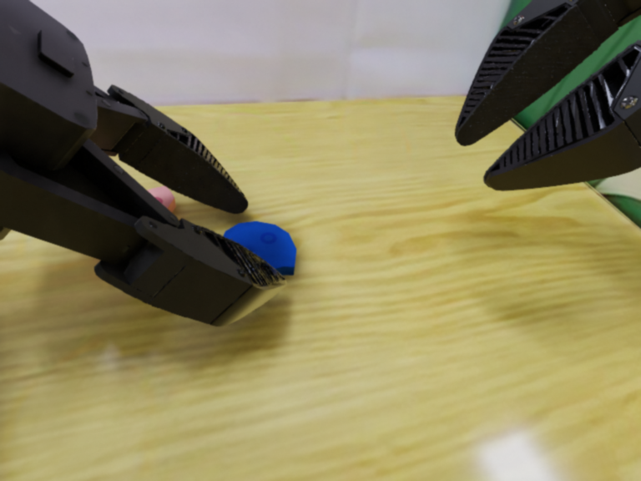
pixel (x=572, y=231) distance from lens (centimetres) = 31
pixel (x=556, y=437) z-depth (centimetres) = 20
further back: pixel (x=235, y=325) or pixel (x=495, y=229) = pixel (x=495, y=229)
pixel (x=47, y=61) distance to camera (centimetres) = 14
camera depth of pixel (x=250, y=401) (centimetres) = 19
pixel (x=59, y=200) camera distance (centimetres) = 13
